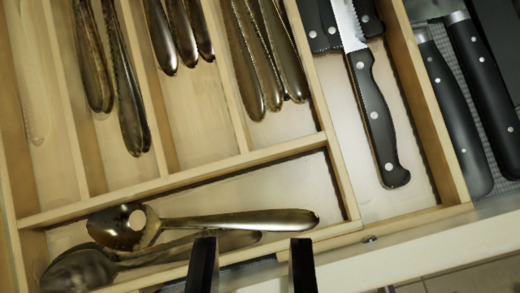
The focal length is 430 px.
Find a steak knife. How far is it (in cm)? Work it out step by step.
Location: (396, 178)
Opposite edges: (356, 96), (380, 89)
Apparent size = √((380 − 356)² + (96 − 89)²) = 25 px
Physical size ≈ 1.8 cm
Depth = focal length × physical size ÷ apparent size = 430 × 1.8 ÷ 25 = 31.0 cm
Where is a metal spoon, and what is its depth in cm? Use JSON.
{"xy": [75, 266], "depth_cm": 32.8}
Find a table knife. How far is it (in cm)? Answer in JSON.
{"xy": [270, 81], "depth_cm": 32.8}
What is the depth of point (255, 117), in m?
0.328
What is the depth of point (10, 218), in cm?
31.3
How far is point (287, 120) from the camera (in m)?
0.327
